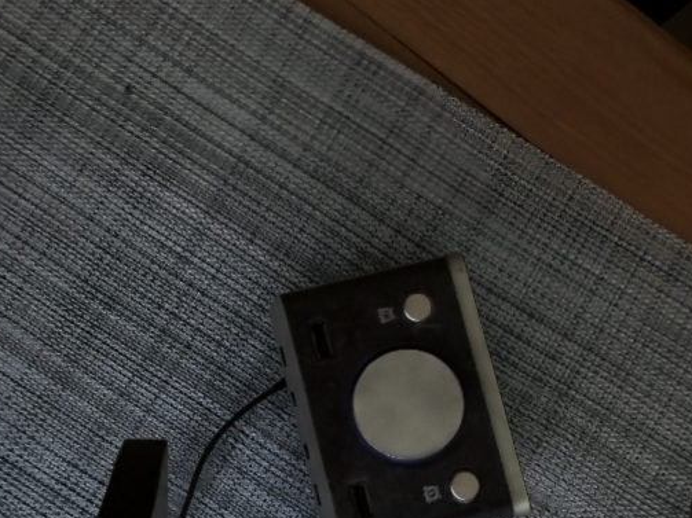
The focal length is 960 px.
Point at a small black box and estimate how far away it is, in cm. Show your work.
Position in the image: (381, 481)
Endpoints: (298, 432), (496, 379)
Apparent span = √((496 − 298)² + (432 − 379)²) = 205 px
Actual span ≈ 7.8 cm
Depth = focal length × actual span ÷ apparent span = 960 × 7.8 ÷ 205 = 36.5 cm
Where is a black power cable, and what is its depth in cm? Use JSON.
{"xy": [183, 514], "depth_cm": 38.7}
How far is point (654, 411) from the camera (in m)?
0.41
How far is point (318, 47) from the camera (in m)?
0.42
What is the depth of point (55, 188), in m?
0.41
